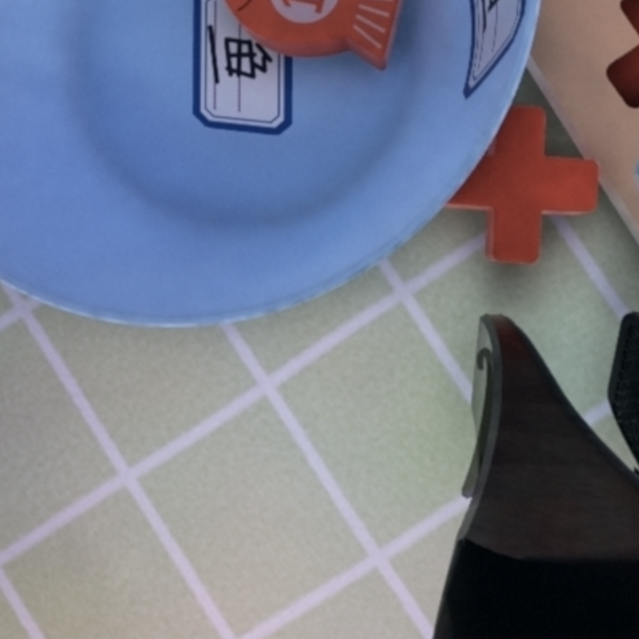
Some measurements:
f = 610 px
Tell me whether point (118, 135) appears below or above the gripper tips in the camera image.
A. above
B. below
A. above
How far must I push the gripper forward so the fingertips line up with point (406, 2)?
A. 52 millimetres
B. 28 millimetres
A. 52 millimetres
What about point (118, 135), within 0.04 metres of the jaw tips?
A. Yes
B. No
B. No
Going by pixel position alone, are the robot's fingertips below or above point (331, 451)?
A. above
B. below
A. above
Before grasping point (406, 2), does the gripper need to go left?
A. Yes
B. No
A. Yes
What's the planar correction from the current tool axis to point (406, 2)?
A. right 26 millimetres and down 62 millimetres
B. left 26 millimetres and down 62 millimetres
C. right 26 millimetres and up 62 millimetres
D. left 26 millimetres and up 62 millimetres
D. left 26 millimetres and up 62 millimetres
